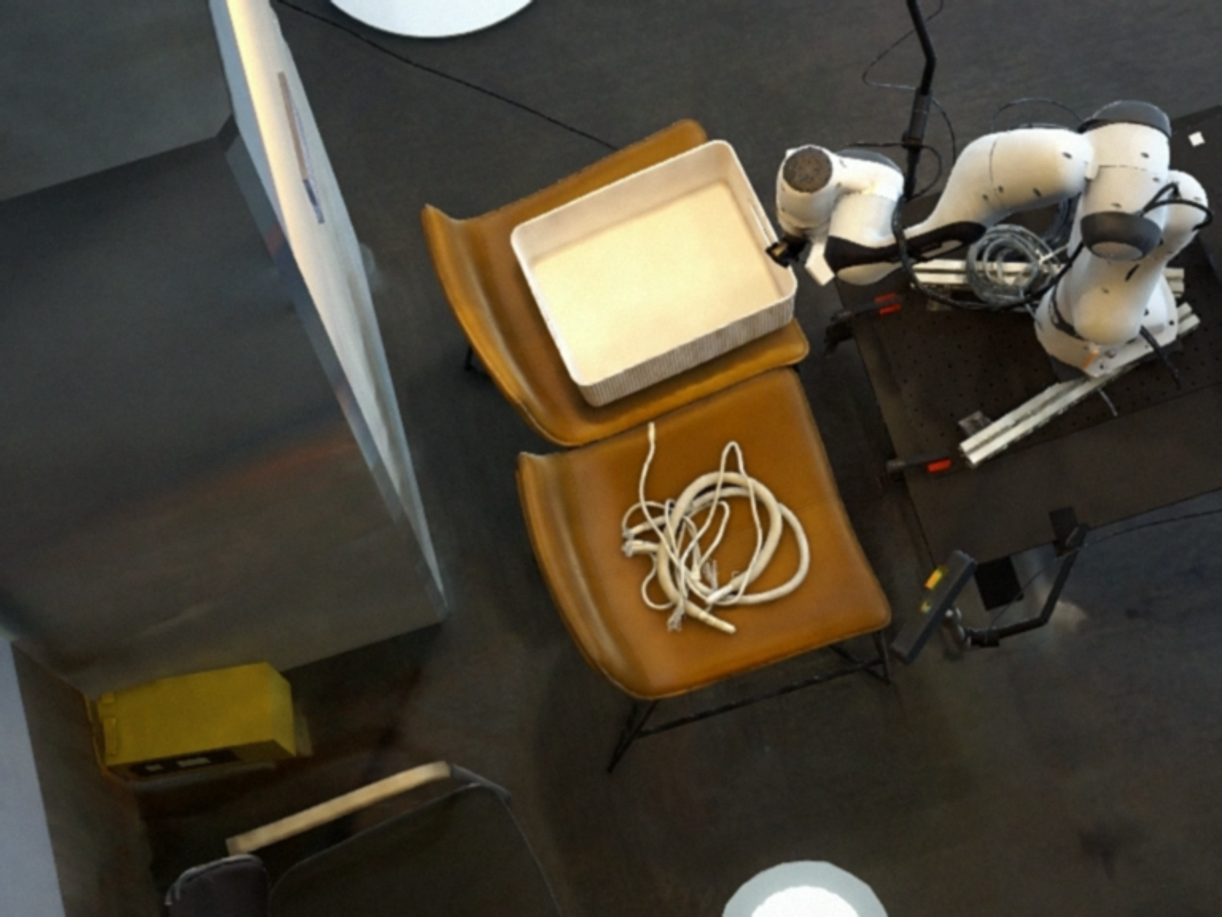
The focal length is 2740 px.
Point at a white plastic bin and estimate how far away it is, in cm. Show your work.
Location: (659, 312)
Opposite edges: (546, 322), (769, 222)
Apparent size = √((769 - 546)² + (322 - 222)²) = 244 px
Actual size ≈ 40.0 cm
Distance = focal length · actual size / apparent size = 2740 · 40.0 / 244 = 449.2 cm
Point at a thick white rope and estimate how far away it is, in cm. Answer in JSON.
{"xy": [759, 487], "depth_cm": 434.7}
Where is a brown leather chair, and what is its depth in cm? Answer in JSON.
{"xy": [635, 642], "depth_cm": 428.7}
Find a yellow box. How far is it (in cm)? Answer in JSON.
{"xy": [155, 718], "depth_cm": 473.6}
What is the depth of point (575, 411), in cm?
437.0
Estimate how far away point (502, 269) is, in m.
4.432
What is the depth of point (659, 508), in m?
4.369
